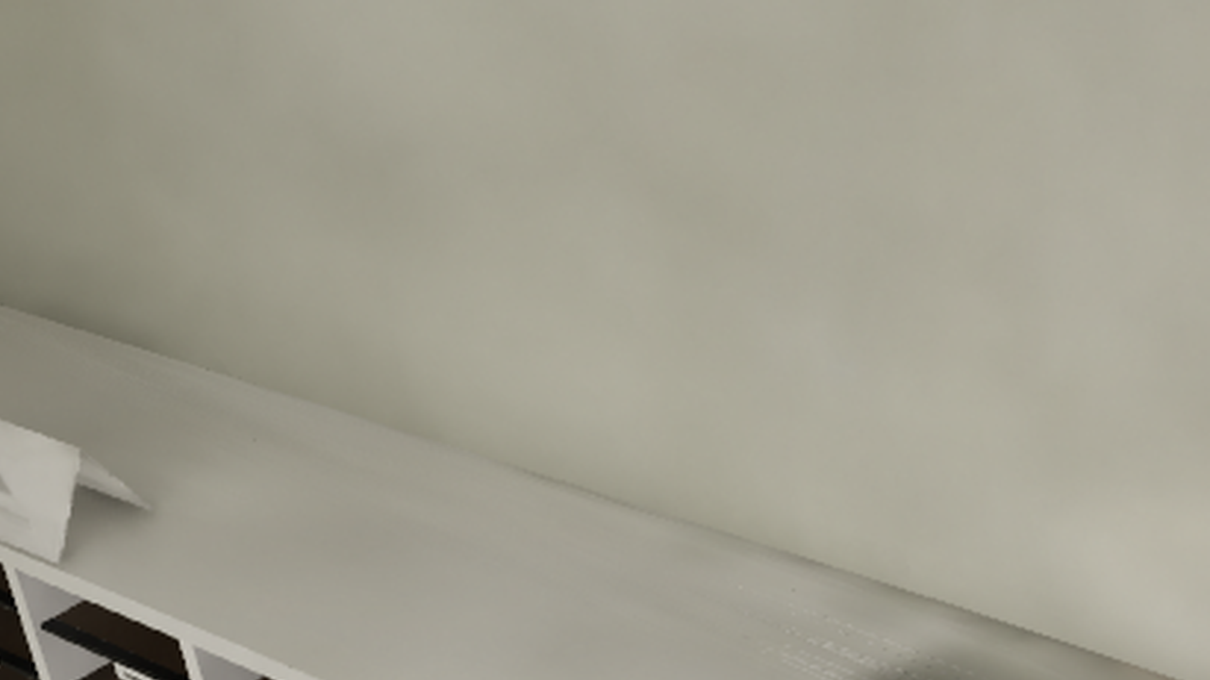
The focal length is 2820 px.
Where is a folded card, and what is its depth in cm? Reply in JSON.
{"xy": [27, 498], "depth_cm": 232.5}
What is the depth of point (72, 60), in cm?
252.9
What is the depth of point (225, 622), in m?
2.146
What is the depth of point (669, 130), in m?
1.973
